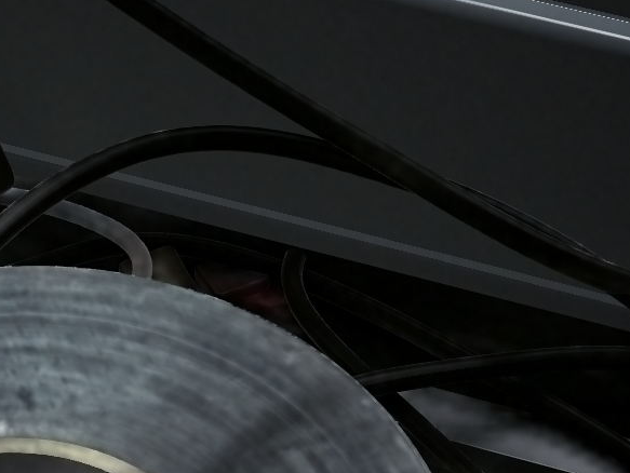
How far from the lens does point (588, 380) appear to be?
2.876ft

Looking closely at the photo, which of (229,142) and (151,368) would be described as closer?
(151,368)

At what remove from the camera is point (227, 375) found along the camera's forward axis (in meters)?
0.734

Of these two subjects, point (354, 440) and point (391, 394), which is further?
point (391, 394)

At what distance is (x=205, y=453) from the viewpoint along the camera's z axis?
724mm

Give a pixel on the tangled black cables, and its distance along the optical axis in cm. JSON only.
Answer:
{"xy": [476, 210], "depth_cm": 85.6}

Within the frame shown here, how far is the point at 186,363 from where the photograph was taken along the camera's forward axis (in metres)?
0.736

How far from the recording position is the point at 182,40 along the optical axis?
0.863 m

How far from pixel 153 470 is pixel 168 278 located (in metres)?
0.165

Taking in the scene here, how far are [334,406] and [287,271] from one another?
0.158 meters

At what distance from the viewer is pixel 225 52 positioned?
2.831 ft

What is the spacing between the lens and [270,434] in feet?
2.380

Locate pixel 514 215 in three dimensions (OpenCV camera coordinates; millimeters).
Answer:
(38, -4, 859)

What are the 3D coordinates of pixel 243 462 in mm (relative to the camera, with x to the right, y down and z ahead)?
(-11, 36, 722)

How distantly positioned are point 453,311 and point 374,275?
0.058ft

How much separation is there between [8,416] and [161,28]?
14.9cm

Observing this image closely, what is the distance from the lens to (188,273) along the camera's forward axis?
34.93 inches
